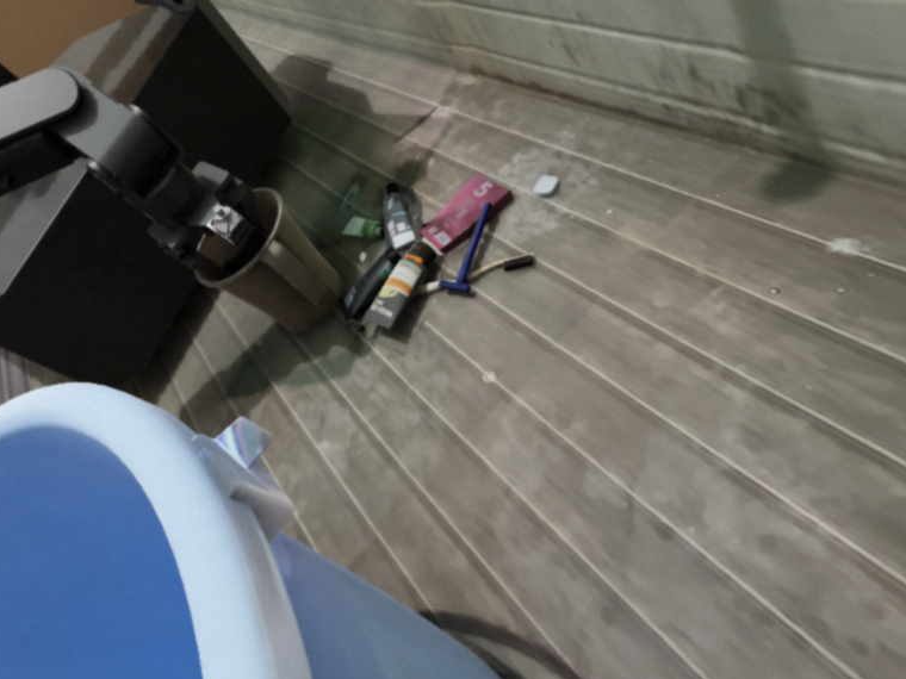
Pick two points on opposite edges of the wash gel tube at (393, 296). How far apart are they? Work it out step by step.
Real span ≈ 8.7 cm
Opposite edges: (376, 323), (417, 262)
Span in the image = √((417 − 376)² + (323 − 262)²) = 73 px
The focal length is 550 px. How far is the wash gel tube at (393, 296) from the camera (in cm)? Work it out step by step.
Depth = focal length × real span ÷ span in the image = 550 × 8.7 ÷ 73 = 65.5 cm
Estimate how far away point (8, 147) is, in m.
0.489
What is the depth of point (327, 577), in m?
0.252
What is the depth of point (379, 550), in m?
0.539
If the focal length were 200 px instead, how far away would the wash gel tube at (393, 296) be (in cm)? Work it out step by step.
Depth = focal length × real span ÷ span in the image = 200 × 8.7 ÷ 73 = 23.8 cm
